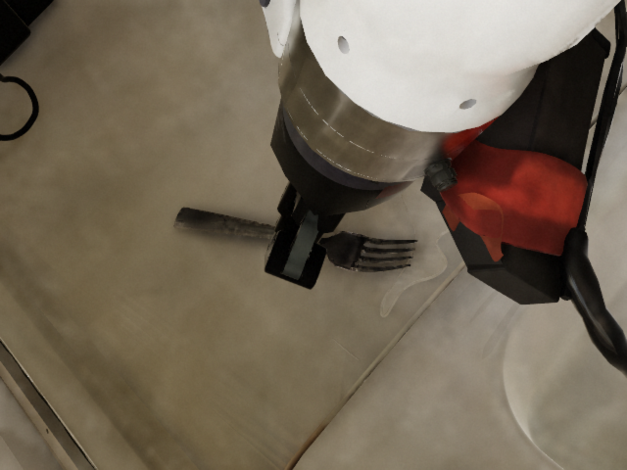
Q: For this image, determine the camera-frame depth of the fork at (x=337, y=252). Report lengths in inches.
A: 17.8 inches
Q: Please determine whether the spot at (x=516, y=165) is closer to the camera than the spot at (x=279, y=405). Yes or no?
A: yes
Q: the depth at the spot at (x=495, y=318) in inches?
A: 15.4 inches
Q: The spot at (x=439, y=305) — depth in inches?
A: 16.0 inches
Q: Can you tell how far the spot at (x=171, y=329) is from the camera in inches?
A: 18.3 inches
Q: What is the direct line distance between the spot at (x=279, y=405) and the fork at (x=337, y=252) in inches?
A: 4.3 inches
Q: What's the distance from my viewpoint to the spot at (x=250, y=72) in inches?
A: 21.8 inches
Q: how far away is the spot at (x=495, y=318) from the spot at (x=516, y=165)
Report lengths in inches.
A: 5.7 inches
